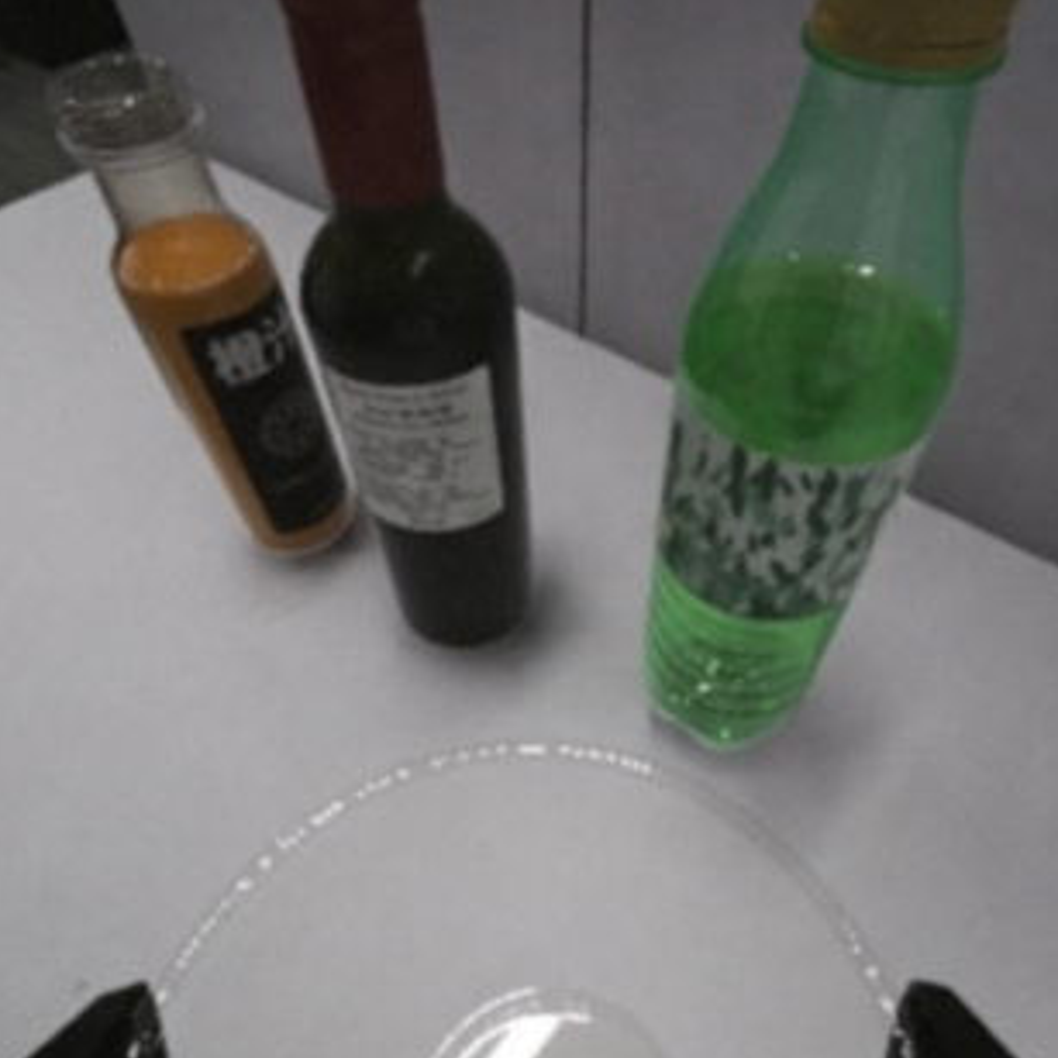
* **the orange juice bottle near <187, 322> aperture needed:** 4.9 centimeters
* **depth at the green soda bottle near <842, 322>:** 14.6 centimeters
